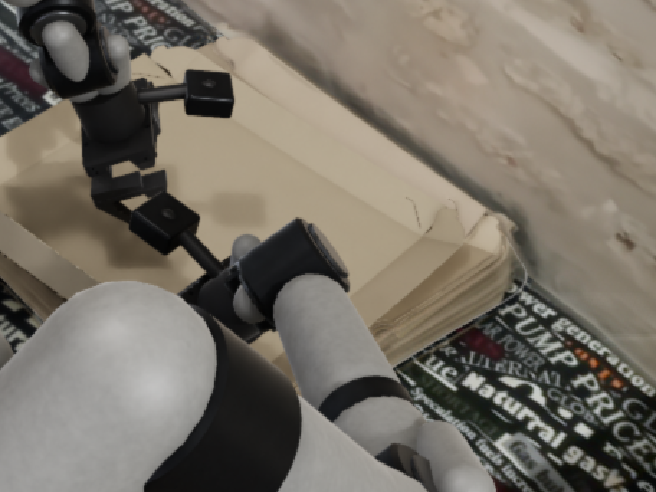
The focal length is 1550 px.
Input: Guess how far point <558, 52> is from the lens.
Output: 148 cm
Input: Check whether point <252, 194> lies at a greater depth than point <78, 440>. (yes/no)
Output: yes
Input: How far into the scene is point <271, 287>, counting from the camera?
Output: 108 cm
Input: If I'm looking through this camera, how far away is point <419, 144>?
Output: 167 cm
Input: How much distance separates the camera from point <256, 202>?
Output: 153 cm
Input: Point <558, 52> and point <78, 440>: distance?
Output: 95 cm
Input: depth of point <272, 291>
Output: 108 cm
